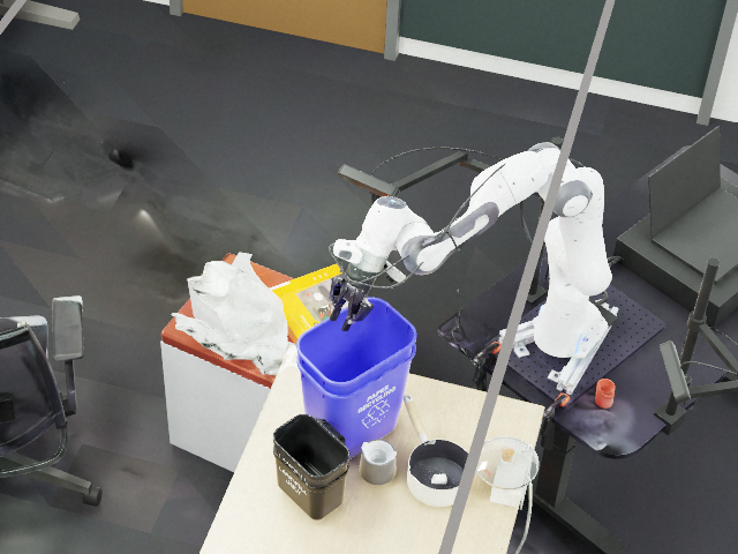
1. How far back from the lens is the white plastic bag located at column 232, row 332 in m?
4.35 metres.
2. Estimate depth: the dark grey box located at column 659, row 264. (in m)
4.44 metres.
3. Hey, which is nearer the camera, the small black bin located at column 319, row 504 or the point at column 239, row 434?
The small black bin located at column 319, row 504.
